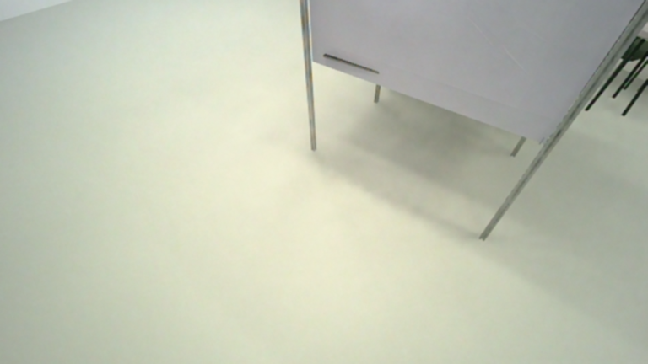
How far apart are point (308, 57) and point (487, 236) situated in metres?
1.420

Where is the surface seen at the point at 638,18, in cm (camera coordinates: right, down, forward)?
(86.0, -44.9, 81.7)

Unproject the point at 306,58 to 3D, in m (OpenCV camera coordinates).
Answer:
(-0.098, -0.701, 1.692)

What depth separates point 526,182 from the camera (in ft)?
4.337

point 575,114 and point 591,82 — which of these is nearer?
point 591,82

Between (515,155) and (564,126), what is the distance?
1.131 metres

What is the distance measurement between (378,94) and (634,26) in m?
1.790

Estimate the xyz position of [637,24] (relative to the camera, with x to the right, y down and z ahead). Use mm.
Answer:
(873, -438, 832)

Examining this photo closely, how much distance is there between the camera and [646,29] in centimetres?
202.3

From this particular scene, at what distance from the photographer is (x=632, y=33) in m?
0.848

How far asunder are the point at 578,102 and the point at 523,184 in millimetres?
427

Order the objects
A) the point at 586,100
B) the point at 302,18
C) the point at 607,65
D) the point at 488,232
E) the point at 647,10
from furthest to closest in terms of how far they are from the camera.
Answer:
the point at 488,232
the point at 302,18
the point at 586,100
the point at 607,65
the point at 647,10

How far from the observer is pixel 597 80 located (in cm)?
95.9

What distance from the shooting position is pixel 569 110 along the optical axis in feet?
3.448

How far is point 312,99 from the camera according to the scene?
1.909m

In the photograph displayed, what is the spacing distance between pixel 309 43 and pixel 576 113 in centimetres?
124.7

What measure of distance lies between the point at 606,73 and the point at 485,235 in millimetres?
988

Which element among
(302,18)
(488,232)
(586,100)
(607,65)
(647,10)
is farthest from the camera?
(488,232)

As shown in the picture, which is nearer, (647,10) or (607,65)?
(647,10)

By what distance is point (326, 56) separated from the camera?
161.3 cm

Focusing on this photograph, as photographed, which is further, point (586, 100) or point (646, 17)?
point (586, 100)

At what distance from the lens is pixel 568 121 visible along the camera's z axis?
1083 mm

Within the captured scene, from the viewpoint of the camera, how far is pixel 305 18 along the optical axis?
1.529 m
